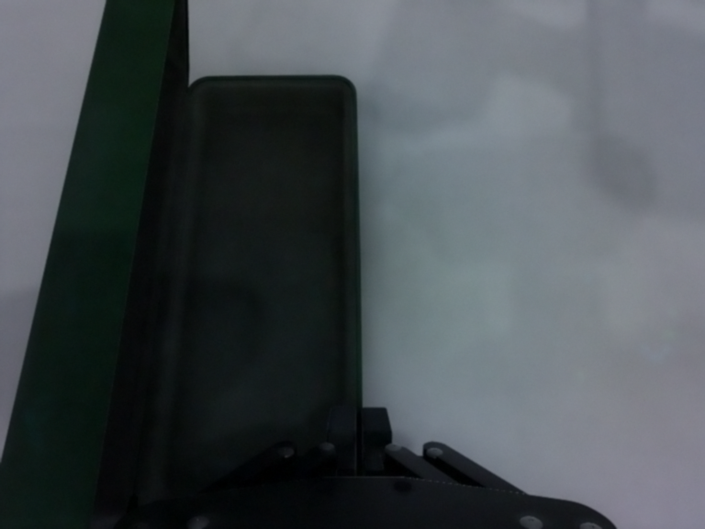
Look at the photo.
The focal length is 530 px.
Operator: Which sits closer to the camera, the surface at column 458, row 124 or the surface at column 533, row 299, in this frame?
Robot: surface at column 533, row 299
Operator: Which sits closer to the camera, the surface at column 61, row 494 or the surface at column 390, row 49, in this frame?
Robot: surface at column 61, row 494
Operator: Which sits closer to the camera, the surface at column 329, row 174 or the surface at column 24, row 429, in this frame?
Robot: surface at column 24, row 429
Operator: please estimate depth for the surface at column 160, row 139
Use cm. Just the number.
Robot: 19.1
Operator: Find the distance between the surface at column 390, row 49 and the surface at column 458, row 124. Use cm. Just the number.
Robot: 5.3
